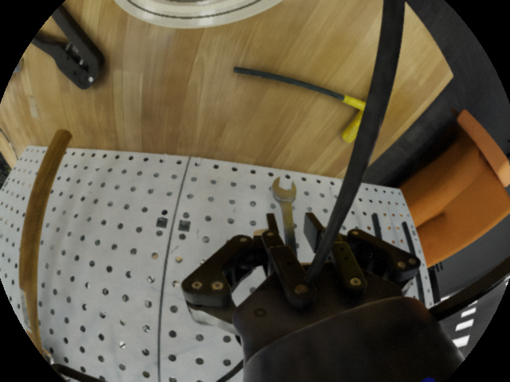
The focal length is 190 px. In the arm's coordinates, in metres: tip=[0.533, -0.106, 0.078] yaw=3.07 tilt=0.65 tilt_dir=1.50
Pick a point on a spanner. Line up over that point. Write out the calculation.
Spanner: at (278, 192)
Going straight down, the gripper lands at: (278, 145)
Error right in the image: about -0.007 m
Error up in the image: about -0.003 m
Image right, in the arm's axes = (cos(yaw), sin(yaw)) = (cos(3.07), sin(3.07)) = (-0.997, 0.072)
Image up, in the arm's axes = (-sin(yaw), cos(yaw)) = (-0.072, -0.997)
Move = error right * image right + error up * image up = -0.007 * (-0.997, 0.072) + (-0.003) * (-0.072, -0.997) = (0.007, 0.002) m
Goal = tip + move = (0.533, -0.106) + (0.007, 0.002) = (0.540, -0.104) m
Length of the move = sqrt(0.007^2 + 0.002^2) = 0.007 m
Lined up before the move (within 0.02 m)? 0.007 < 0.02, so yes
